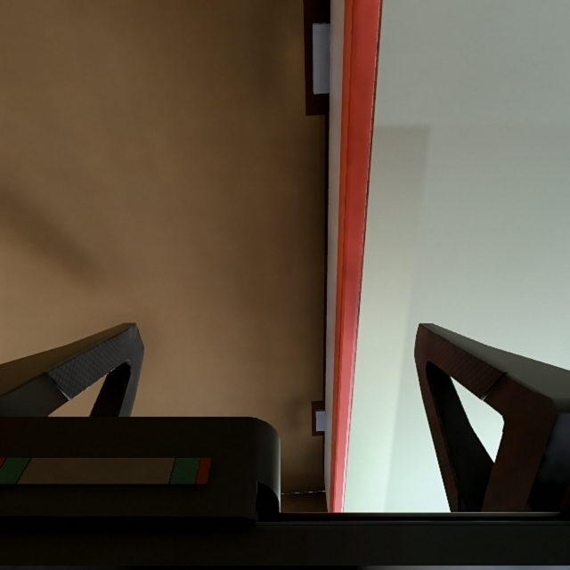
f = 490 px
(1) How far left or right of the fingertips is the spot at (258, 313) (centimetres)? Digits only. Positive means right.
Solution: -0.7
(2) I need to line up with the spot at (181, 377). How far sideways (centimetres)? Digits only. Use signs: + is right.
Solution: -4.0
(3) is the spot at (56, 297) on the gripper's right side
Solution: no
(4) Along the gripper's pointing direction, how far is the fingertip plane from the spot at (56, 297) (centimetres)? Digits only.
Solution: 0.8
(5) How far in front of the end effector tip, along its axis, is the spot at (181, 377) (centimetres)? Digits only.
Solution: 2.1
